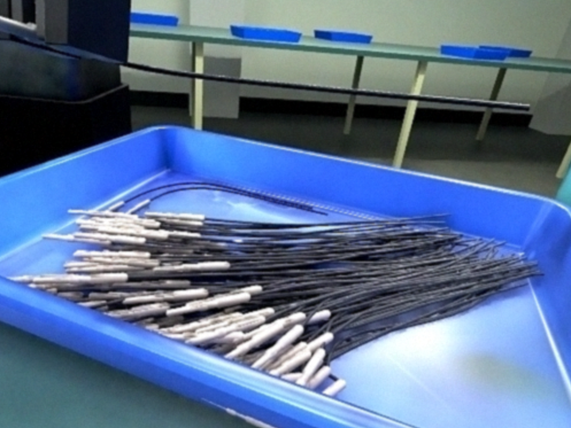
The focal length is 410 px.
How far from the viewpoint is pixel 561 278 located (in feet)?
0.90

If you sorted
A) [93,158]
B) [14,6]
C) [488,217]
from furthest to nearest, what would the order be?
[488,217]
[93,158]
[14,6]

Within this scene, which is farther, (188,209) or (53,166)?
(188,209)

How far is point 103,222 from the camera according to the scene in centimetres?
25.4

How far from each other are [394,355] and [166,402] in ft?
0.38

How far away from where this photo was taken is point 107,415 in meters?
0.16

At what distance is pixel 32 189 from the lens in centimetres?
27.0

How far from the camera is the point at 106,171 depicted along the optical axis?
0.33 meters

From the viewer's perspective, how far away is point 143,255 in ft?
0.76

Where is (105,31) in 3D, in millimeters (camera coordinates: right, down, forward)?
(-50, -51, 114)

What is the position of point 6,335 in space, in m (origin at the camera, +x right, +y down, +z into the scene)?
(-0.139, 0.061, 0.195)

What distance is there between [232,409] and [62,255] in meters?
0.16

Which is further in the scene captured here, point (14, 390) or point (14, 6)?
point (14, 390)

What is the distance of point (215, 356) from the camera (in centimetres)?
14.2

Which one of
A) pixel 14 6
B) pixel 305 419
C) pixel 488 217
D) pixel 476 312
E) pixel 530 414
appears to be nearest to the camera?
pixel 14 6

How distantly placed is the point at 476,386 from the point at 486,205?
0.18 metres

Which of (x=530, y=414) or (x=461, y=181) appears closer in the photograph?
(x=530, y=414)

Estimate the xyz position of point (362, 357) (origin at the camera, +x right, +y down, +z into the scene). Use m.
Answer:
(0.039, 0.074, 0.211)

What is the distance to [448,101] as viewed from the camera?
0.15 m

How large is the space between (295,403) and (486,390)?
0.12 m

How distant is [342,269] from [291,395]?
0.411ft

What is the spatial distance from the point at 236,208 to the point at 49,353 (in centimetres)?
19.3

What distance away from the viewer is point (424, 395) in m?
0.19
